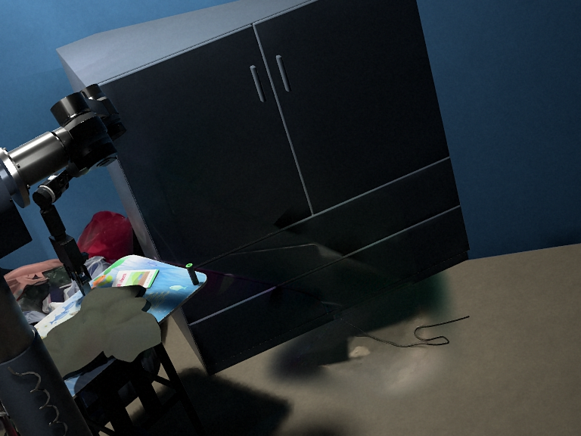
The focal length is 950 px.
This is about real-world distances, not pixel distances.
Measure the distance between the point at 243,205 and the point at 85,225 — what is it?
0.848 metres

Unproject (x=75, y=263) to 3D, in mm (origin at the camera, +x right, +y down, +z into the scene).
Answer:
(-641, 136, 2827)

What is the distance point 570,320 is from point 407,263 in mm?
609

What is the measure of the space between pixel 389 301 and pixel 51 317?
1208 mm

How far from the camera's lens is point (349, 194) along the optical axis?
3205mm

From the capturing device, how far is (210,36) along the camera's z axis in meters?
2.849

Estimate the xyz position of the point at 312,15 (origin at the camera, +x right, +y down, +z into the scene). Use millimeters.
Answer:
(68, -616, 2891)

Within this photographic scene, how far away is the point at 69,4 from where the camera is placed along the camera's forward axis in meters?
3.150

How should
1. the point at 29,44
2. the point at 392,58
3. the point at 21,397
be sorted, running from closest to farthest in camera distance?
the point at 21,397
the point at 392,58
the point at 29,44

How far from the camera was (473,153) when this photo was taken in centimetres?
326.9

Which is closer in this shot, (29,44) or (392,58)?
(392,58)

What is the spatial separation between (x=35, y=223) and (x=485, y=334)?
1.752m

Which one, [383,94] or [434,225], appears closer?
[383,94]

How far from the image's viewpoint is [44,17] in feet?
10.462

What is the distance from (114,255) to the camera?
11.315ft

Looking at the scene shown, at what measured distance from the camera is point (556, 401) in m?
2.814

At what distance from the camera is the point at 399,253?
3379mm

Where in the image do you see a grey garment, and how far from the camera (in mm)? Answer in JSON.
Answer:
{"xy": [103, 325], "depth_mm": 2680}
